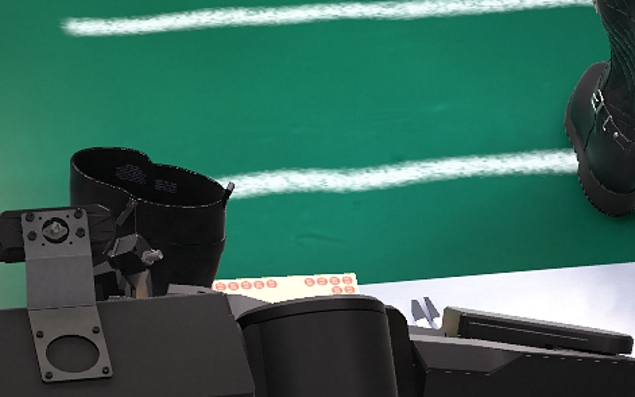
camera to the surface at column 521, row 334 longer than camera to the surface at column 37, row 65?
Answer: no
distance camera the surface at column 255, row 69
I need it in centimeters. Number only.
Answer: 305
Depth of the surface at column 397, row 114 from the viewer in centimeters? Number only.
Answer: 302
